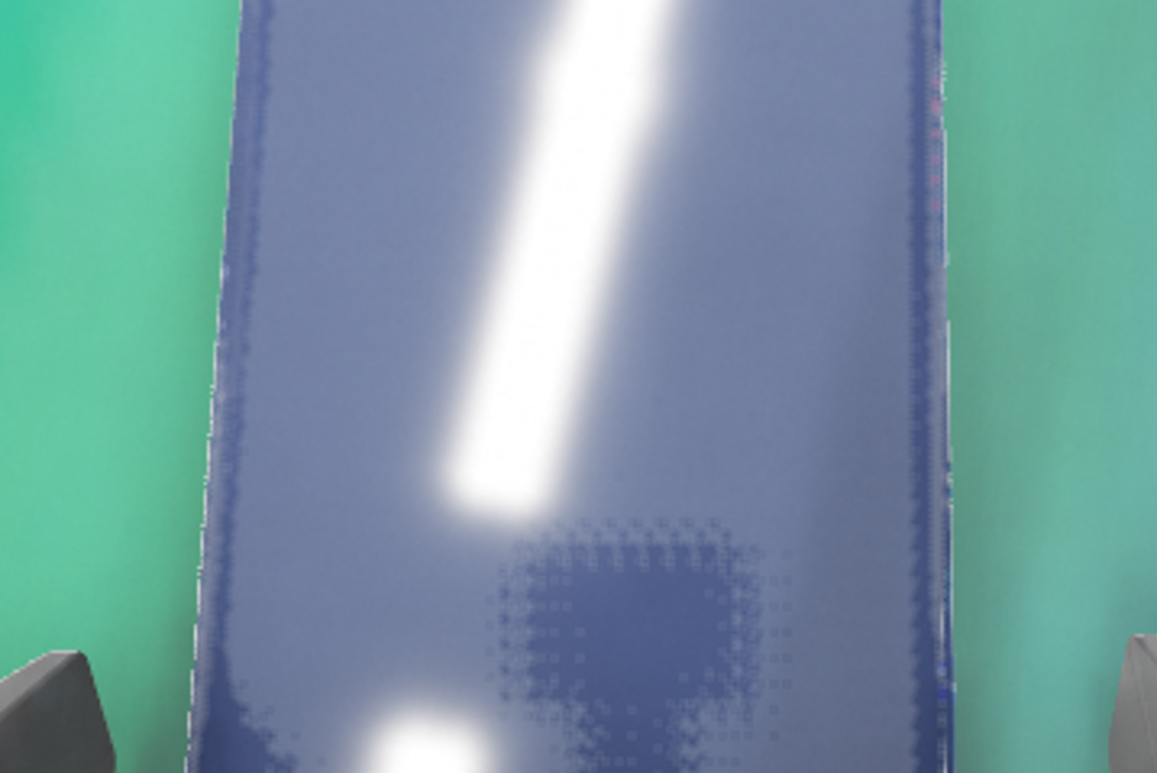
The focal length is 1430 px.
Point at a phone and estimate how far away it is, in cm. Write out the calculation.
Location: (515, 250)
Edge pixels: (206, 468), (949, 468)
Span in pixels = 949 − 206 = 743 px
Actual span ≈ 7.2 cm
Depth = focal length × actual span ÷ span in pixels = 1430 × 7.2 ÷ 743 = 13.9 cm
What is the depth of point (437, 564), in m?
0.136
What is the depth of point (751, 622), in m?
0.136
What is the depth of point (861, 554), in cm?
13.7
